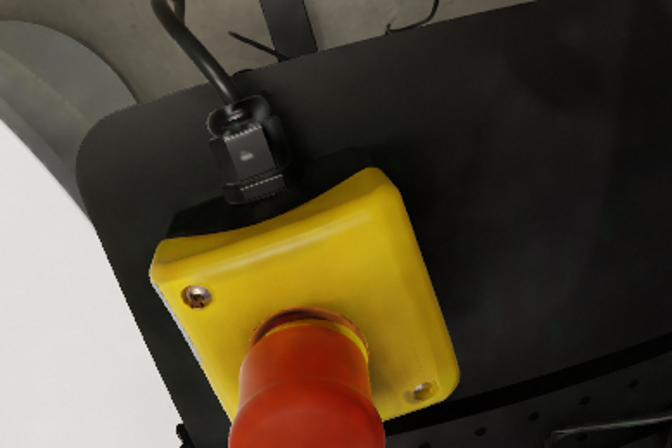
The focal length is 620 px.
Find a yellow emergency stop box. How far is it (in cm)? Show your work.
Location: (334, 208)
Endpoints: (169, 310), (411, 226)
Apparent span = sqrt((411 - 169)**2 + (310 - 226)**2) = 256 px
Physical span ~ 7.2 cm
Depth = focal length * physical span / apparent span = 620 * 7.2 / 256 = 17.4 cm
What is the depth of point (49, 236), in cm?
39.2
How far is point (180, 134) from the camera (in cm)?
20.9
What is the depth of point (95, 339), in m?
0.426
